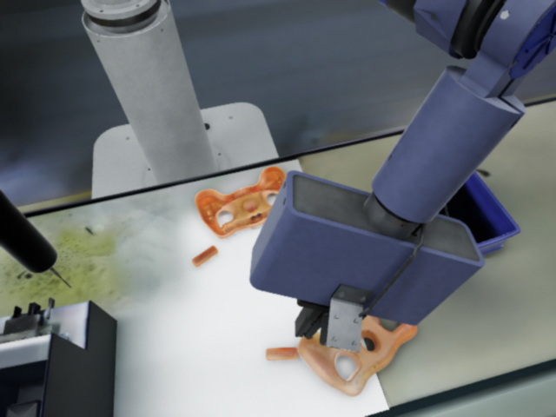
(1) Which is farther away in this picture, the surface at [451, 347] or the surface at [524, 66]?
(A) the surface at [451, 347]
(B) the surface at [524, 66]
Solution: (A)
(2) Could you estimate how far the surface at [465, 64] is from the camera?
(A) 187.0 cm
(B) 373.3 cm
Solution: (A)
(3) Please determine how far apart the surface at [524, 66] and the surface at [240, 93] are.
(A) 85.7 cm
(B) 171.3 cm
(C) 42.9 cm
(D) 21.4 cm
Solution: (B)
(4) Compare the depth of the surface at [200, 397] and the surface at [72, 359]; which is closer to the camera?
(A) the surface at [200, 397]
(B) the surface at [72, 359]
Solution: (B)
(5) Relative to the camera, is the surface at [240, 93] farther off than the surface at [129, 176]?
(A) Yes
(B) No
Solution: (A)
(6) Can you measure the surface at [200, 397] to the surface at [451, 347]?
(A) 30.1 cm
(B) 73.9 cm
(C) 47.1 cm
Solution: (A)
